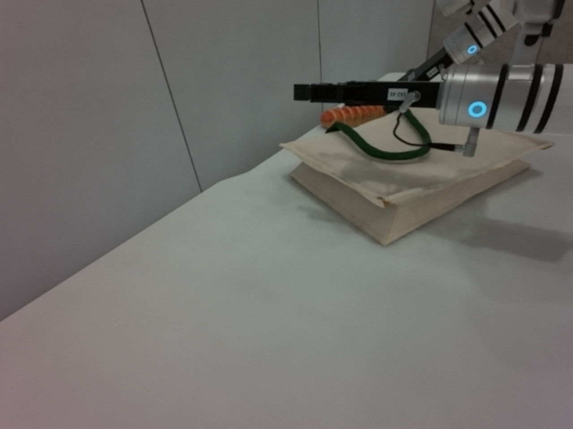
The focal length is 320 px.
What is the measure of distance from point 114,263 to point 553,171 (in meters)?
0.642

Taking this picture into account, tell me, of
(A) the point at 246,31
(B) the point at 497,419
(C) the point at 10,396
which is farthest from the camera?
(A) the point at 246,31

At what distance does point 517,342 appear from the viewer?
27.3cm

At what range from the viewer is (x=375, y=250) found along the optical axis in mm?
384

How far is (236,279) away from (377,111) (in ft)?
1.669

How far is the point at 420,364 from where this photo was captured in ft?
0.878

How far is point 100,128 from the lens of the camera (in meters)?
0.390

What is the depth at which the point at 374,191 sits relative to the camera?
0.376 m

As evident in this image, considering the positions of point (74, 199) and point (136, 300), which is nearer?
point (136, 300)

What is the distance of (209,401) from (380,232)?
260 mm

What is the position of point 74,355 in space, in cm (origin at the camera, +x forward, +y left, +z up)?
(31.2, 20.8, -13.8)

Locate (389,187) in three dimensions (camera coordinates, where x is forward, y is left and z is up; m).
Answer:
(0.378, -0.123, 0.033)

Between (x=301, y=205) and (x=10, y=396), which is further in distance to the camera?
(x=301, y=205)

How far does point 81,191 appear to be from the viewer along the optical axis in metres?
0.393

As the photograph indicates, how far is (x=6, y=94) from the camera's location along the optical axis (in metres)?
0.313

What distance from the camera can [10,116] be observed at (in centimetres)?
32.0

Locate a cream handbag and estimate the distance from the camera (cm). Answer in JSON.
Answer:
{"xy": [420, 151], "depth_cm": 45.0}

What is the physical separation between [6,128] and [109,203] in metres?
0.135
